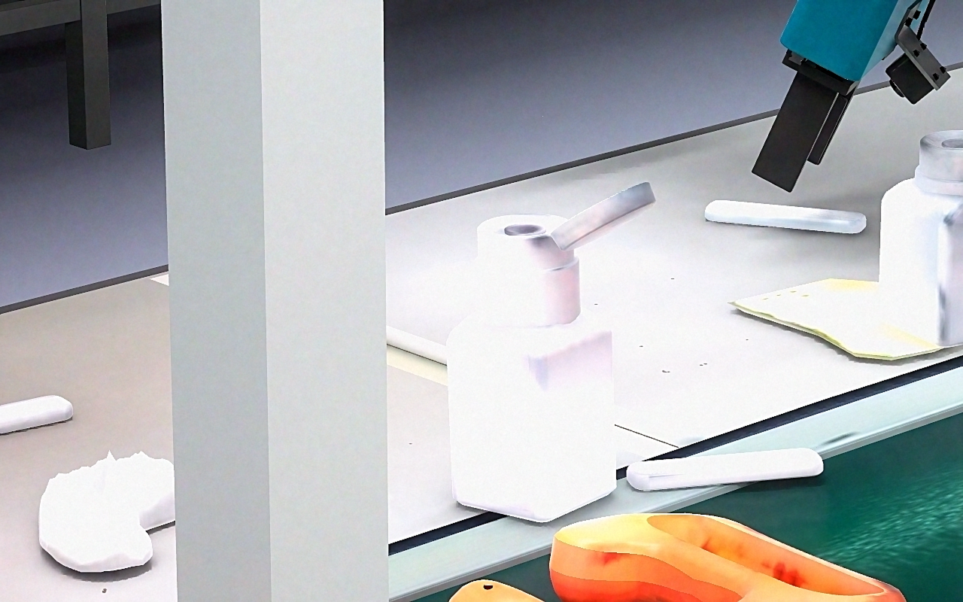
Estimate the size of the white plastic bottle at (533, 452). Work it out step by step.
Physical span ≈ 8.4 cm
Endpoints: (528, 326), (536, 522)
Span in the image = √((536 - 528)² + (522 - 326)²) = 196 px
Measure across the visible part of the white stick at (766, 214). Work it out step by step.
Physical span ≈ 8.8 cm
Endpoints: (705, 209), (865, 223)
Span in the image = √((865 - 705)² + (223 - 209)²) = 161 px
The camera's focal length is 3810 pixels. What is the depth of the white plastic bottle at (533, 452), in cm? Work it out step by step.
Depth = focal length · physical span / span in the image = 3810 · 8.4 / 196 = 163.3 cm
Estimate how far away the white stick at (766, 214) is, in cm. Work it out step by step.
Depth = focal length · physical span / span in the image = 3810 · 8.8 / 161 = 208.2 cm
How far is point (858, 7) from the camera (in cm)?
193.5
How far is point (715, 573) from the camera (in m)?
1.489
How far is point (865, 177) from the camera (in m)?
2.143
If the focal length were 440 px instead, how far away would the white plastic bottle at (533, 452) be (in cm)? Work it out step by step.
Depth = focal length · physical span / span in the image = 440 · 8.4 / 196 = 18.9 cm
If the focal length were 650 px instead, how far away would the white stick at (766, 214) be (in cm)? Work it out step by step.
Depth = focal length · physical span / span in the image = 650 · 8.8 / 161 = 35.5 cm
